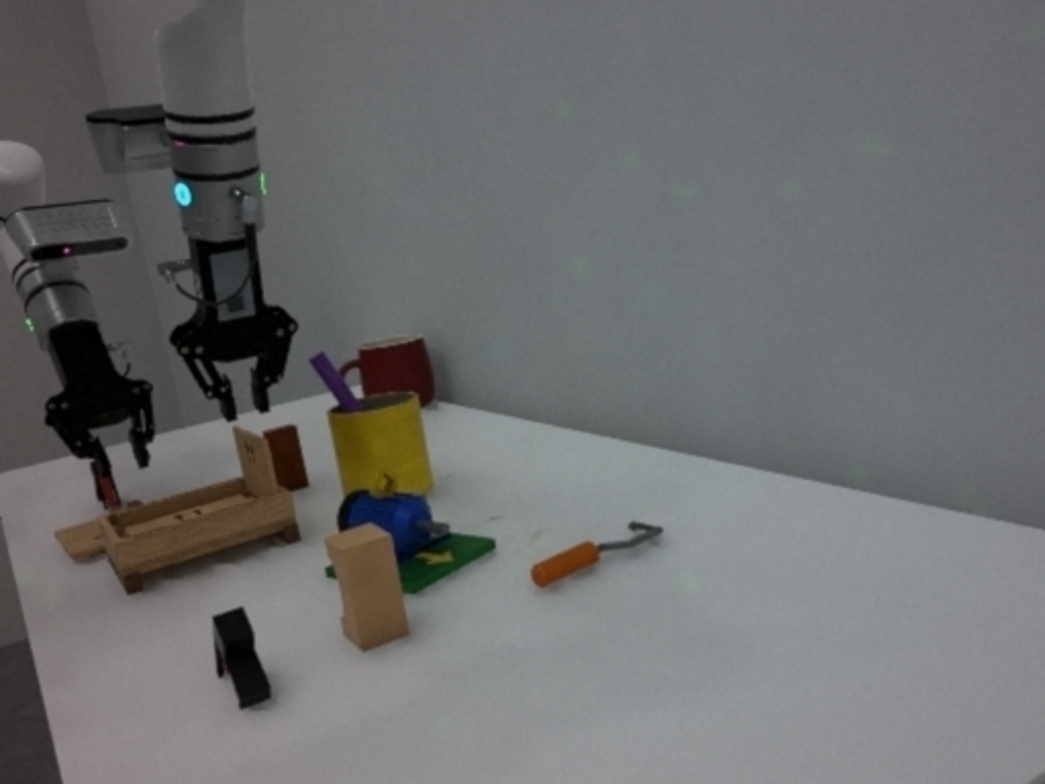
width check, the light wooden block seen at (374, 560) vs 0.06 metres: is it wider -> No
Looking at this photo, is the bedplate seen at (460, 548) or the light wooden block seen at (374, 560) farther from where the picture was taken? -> The bedplate
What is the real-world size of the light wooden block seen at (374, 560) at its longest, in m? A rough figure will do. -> About 0.07 metres
